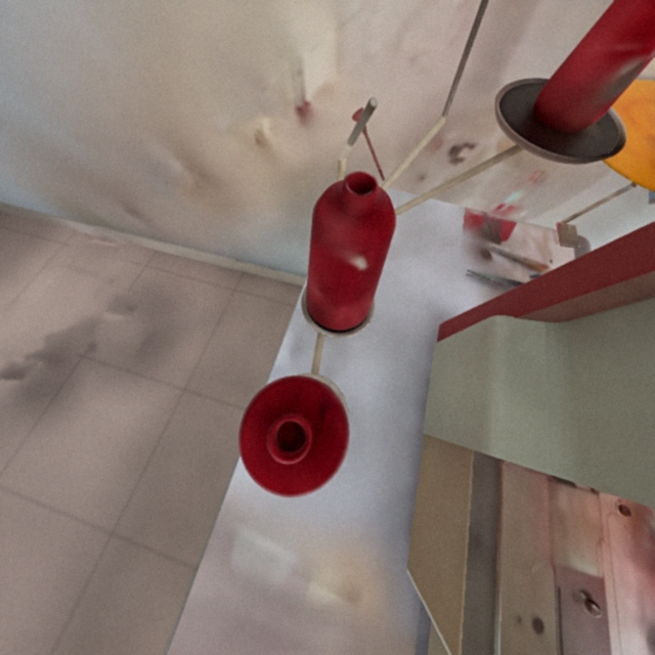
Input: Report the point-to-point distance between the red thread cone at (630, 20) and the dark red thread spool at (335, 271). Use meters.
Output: 0.319
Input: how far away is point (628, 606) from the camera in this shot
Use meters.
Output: 0.165
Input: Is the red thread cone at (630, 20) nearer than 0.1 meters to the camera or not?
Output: no
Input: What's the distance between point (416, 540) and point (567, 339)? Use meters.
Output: 0.263
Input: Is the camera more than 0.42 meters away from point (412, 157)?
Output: no
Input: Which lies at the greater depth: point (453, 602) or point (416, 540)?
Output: point (416, 540)
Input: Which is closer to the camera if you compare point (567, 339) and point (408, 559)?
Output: point (567, 339)
